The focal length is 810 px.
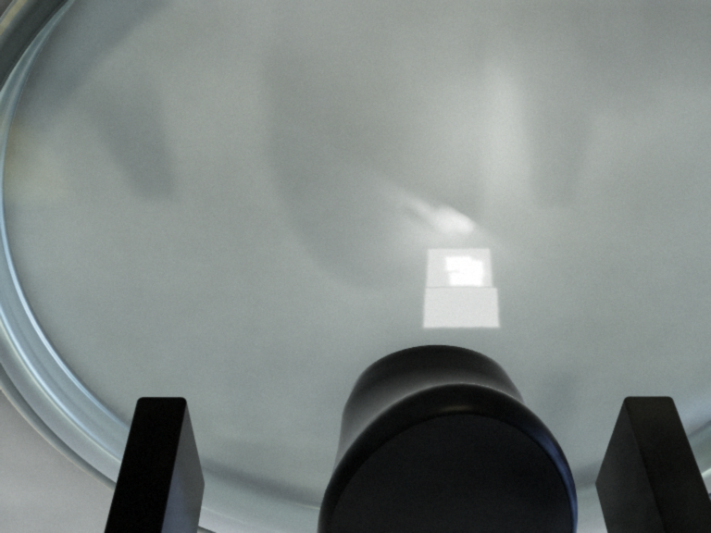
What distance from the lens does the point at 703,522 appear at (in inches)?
3.88

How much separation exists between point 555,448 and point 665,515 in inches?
0.64

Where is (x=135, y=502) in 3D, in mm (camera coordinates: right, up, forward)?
(-27, -29, 101)

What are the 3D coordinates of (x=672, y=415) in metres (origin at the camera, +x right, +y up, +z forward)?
(0.043, -0.020, 0.111)

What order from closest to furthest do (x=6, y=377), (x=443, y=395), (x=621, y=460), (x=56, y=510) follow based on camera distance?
(x=443, y=395) → (x=621, y=460) → (x=6, y=377) → (x=56, y=510)

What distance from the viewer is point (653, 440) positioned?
108mm

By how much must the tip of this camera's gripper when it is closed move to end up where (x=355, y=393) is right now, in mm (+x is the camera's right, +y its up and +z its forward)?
(-7, 3, 0)

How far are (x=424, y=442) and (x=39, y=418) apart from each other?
0.098 meters

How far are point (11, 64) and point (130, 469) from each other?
58 mm

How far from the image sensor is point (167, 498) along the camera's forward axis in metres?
0.102

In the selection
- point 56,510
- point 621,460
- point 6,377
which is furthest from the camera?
point 56,510

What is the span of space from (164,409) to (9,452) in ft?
0.335

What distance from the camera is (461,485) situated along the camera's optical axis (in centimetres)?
9.9

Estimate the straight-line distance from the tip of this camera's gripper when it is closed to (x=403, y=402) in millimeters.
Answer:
29

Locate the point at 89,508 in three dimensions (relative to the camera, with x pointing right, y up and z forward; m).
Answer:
(-0.068, -0.062, 0.208)

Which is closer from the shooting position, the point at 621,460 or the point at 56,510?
the point at 621,460

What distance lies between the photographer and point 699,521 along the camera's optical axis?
3.89 inches

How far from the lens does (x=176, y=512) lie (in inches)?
4.19

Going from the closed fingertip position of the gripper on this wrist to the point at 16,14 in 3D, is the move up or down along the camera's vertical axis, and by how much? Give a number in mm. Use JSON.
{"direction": "up", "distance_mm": 56}

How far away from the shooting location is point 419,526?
104 millimetres

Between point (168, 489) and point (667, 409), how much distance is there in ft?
0.223

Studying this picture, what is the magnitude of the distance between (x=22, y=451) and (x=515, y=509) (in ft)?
0.443

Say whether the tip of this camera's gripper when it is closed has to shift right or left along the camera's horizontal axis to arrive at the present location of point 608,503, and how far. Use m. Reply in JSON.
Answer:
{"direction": "right", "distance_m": 0.030}

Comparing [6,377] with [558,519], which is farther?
[6,377]

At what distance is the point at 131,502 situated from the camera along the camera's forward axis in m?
0.101

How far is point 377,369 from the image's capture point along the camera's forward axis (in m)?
0.124

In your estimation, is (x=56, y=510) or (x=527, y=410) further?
(x=56, y=510)
